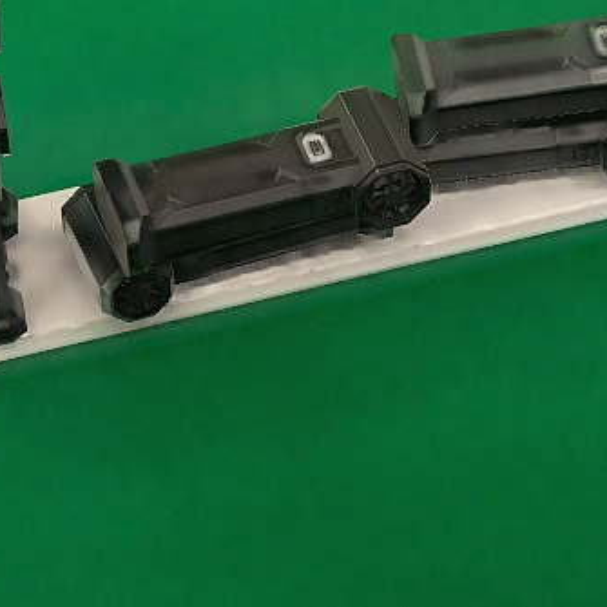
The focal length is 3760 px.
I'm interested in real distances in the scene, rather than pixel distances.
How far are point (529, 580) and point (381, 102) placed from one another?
267 millimetres

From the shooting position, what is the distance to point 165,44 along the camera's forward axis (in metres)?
2.042

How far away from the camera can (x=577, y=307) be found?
1.885m

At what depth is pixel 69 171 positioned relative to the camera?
1.971 metres

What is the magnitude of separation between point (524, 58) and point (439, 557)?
0.915ft

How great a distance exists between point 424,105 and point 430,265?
85 millimetres

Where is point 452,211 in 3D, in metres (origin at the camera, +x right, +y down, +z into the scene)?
(0.076, -0.047, 1.919)

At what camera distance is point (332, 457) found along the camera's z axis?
1.817 m

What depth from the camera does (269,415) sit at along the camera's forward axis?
183.8 cm

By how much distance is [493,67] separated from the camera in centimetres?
189.5

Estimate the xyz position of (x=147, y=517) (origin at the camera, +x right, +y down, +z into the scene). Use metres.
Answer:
(-0.074, 0.102, 1.793)

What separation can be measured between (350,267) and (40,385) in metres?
0.169

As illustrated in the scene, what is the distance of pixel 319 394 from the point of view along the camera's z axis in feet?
6.062

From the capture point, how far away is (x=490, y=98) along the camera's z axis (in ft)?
6.194

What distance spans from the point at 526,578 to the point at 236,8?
1.458 feet

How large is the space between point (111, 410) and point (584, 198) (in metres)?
0.272

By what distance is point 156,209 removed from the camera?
5.980ft

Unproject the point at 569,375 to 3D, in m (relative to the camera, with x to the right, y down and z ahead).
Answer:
(0.131, 0.036, 1.851)
